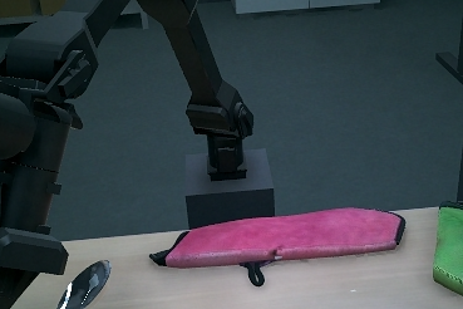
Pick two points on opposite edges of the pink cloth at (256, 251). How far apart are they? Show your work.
True size ≈ 33.3 cm
Endpoints: (155, 263), (402, 235)
Apparent size = √((402 - 155)² + (263 - 235)²) = 249 px
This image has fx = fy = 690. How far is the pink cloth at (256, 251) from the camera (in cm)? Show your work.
Distance = focal length × true size / apparent size = 690 × 33.3 / 249 = 92.3 cm
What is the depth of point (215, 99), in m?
1.013
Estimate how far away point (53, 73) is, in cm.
62.8
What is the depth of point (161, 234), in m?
0.986
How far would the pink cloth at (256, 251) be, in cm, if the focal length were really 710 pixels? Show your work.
Distance = focal length × true size / apparent size = 710 × 33.3 / 249 = 95.0 cm
